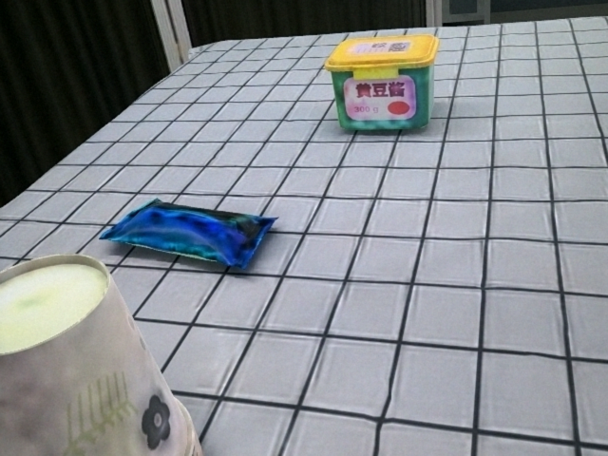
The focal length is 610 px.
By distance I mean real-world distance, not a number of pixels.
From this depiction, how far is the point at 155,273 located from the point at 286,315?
0.10 metres

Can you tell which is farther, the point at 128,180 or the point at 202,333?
the point at 128,180

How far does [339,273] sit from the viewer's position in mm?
354

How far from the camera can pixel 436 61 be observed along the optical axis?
652 millimetres

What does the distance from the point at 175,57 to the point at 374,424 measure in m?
0.89

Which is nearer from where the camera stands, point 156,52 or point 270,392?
point 270,392

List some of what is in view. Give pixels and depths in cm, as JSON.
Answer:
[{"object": "green container", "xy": [371, 103], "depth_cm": 50.3}, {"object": "blue packet", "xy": [138, 228], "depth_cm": 39.4}]

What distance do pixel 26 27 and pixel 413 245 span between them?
766 mm

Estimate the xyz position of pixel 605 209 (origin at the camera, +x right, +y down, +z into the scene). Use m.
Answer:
(0.182, -0.011, 0.369)

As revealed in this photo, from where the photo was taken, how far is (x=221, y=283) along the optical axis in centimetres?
36.0

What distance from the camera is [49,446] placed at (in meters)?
0.20

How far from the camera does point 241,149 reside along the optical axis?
0.52 metres

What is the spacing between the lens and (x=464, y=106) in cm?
53.8

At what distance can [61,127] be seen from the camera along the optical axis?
0.97 m

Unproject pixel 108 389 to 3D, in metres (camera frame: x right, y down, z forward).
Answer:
(-0.064, 0.053, 0.199)

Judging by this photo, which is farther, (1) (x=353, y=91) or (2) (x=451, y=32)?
(2) (x=451, y=32)

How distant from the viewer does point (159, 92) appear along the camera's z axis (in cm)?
68.5

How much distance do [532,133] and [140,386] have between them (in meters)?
0.37
